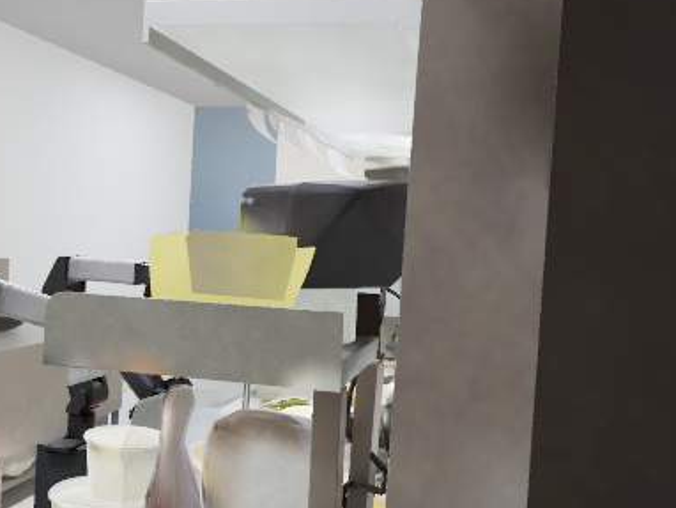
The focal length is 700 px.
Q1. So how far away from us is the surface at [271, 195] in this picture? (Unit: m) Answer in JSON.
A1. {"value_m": 0.78}

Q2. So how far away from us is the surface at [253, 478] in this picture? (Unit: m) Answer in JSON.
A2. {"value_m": 0.78}

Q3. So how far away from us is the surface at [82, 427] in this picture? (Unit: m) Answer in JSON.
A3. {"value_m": 1.76}

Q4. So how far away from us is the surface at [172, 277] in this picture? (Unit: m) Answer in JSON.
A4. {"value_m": 0.74}

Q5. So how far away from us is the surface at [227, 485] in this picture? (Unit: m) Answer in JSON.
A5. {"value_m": 0.80}

